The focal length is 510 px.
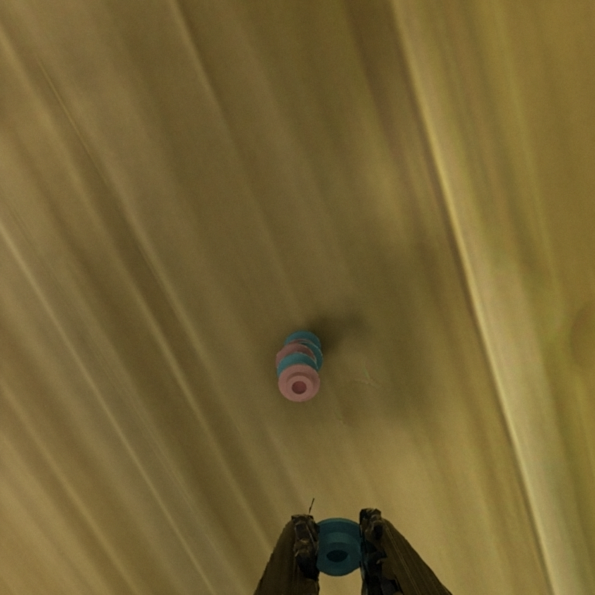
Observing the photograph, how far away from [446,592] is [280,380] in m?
0.085

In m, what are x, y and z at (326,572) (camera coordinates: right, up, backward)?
(0.005, -0.045, -0.084)

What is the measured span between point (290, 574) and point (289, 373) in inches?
3.04

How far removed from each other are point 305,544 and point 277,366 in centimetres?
8.4

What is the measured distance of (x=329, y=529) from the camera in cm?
8.3

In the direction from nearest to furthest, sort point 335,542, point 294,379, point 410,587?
point 410,587 → point 335,542 → point 294,379

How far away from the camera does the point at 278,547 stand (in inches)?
2.81

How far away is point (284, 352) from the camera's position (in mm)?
147

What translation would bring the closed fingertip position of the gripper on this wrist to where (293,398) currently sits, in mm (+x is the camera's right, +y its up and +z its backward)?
(-8, 13, -57)

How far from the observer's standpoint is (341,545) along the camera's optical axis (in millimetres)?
82

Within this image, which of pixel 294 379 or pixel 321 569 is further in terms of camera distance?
pixel 294 379

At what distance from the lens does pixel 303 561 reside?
0.209 ft

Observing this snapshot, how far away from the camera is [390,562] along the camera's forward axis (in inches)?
2.62

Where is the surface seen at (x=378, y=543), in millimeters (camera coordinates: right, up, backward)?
(12, -35, -72)

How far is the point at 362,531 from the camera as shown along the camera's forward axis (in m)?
0.079

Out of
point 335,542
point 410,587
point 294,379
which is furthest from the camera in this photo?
point 294,379

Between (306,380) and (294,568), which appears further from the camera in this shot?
(306,380)

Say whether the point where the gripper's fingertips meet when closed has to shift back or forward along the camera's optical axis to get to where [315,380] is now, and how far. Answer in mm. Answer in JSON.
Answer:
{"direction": "forward", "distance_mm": 55}

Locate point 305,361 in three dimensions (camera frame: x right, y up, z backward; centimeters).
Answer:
(0.2, -1.8, -14.3)

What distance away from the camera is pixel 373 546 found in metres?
0.072

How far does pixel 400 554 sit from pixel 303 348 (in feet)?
0.266

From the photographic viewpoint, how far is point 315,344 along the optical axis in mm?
159

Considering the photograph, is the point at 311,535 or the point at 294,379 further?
the point at 294,379

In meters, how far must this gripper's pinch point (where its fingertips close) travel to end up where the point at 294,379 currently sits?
0.057
